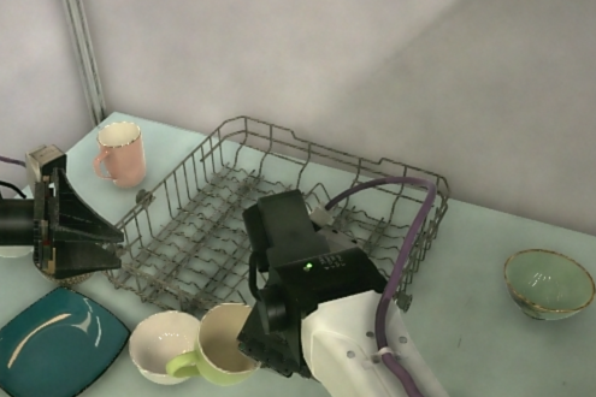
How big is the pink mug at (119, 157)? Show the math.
Actual span ≈ 12.6 cm
Opposite edges: (119, 121), (119, 186)
Span in the image = 186 − 121 = 65 px
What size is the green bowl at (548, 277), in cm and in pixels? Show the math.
Actual span ≈ 12.4 cm
Opposite edges: (505, 284), (594, 284)
Span in the image = 594 − 505 = 89 px
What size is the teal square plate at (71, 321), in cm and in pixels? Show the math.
Actual span ≈ 18.6 cm
Opposite edges: (8, 394), (98, 304)
Span in the image = √((98 − 8)² + (394 − 304)²) = 127 px
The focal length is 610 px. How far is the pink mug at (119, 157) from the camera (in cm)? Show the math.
Distance from the camera = focal length × actual span / span in the image = 610 × 12.6 / 65 = 118.2 cm
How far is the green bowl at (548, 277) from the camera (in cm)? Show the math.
Distance from the camera = focal length × actual span / span in the image = 610 × 12.4 / 89 = 85.0 cm
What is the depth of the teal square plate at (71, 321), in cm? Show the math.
Distance from the camera = focal length × actual span / span in the image = 610 × 18.6 / 127 = 89.3 cm
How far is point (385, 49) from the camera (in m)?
1.014
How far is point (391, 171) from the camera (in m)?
1.162
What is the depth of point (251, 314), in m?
0.596
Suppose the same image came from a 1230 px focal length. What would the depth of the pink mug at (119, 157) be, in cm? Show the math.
Distance from the camera = focal length × actual span / span in the image = 1230 × 12.6 / 65 = 238.4 cm
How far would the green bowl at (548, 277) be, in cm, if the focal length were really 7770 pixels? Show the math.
Distance from the camera = focal length × actual span / span in the image = 7770 × 12.4 / 89 = 1082.6 cm
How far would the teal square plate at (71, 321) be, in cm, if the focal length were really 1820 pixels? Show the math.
Distance from the camera = focal length × actual span / span in the image = 1820 × 18.6 / 127 = 266.6 cm
